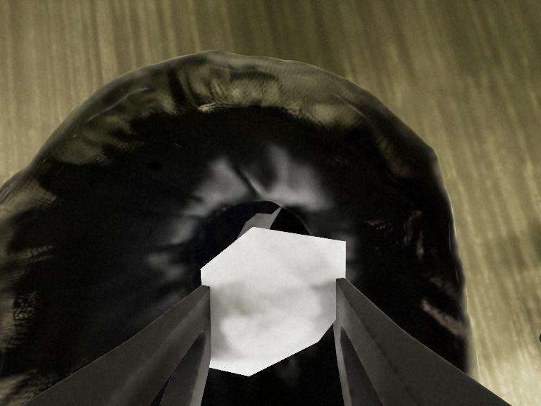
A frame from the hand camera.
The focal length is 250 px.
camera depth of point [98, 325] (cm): 16
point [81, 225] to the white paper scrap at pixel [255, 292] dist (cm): 13
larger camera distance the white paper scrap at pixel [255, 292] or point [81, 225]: point [81, 225]
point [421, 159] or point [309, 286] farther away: point [421, 159]
